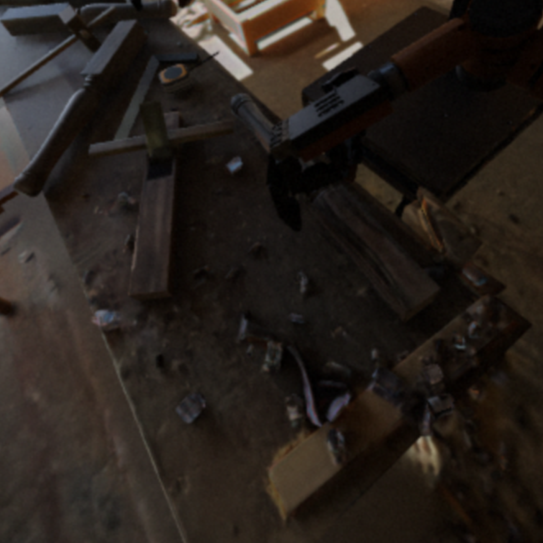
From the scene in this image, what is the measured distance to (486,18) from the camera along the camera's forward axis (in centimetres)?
36.0

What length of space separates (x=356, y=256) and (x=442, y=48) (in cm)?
29.1

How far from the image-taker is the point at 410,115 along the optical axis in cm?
98.9

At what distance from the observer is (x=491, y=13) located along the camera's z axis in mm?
358

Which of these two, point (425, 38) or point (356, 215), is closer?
point (425, 38)

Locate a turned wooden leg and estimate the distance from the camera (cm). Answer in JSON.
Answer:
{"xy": [394, 291], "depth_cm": 50.9}

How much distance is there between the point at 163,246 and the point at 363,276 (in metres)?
0.32

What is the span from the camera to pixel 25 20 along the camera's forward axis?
0.91 m

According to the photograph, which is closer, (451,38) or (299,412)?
(451,38)

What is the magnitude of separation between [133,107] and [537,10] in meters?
0.75

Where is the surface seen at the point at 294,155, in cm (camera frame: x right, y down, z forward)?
(2.8, -14.6, 42.0)

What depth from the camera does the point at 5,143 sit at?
3.757 feet

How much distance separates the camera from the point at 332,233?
58.2 centimetres

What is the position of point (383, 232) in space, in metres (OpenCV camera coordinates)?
(0.161, -0.070, 0.537)

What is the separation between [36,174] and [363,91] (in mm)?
644

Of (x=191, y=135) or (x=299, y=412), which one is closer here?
(x=299, y=412)

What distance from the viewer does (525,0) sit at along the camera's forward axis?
0.34 m

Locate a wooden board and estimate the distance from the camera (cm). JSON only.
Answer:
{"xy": [366, 425], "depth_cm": 51.6}

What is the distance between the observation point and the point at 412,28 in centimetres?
110.4
